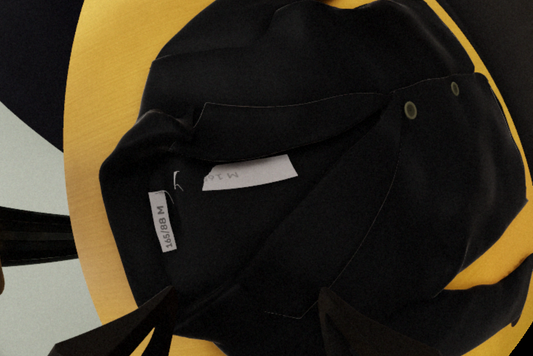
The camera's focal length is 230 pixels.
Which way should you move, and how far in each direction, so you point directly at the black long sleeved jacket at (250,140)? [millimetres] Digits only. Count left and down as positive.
[0, -65]

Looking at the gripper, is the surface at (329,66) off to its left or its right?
right

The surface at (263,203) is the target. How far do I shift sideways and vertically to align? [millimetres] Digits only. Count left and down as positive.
[-13, -6]

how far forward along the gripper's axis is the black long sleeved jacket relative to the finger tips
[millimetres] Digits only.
113

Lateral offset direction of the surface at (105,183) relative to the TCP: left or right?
left

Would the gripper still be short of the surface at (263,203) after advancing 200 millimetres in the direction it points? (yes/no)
no

